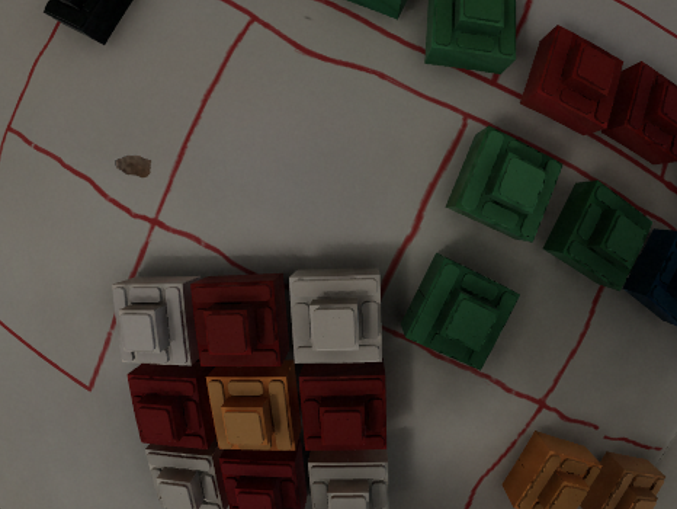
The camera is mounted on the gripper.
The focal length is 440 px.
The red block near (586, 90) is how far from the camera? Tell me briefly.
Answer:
About 13.5 cm.
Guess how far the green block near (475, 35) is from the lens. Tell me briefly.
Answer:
About 13.8 cm.
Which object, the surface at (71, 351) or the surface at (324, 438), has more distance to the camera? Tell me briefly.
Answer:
The surface at (71, 351), I'd say.
